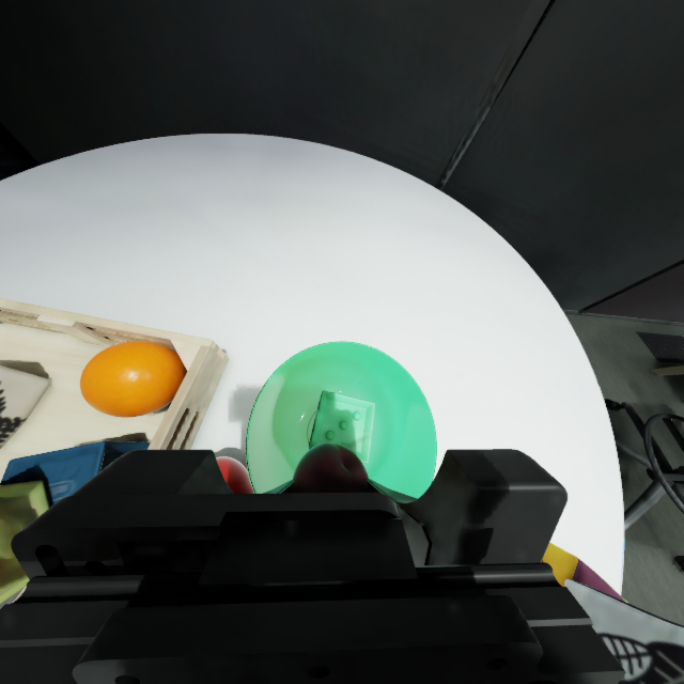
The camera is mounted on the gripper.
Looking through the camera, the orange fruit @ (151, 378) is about 0.176 m away.
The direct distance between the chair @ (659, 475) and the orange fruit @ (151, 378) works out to 1.580 m.
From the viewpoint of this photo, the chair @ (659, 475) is 0.791 m away.
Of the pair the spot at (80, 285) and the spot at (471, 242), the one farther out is the spot at (471, 242).
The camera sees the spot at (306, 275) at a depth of 0.338 m.
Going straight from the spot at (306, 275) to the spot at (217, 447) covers 0.261 m.
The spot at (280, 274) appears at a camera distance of 0.331 m.
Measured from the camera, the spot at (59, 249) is 0.287 m away.
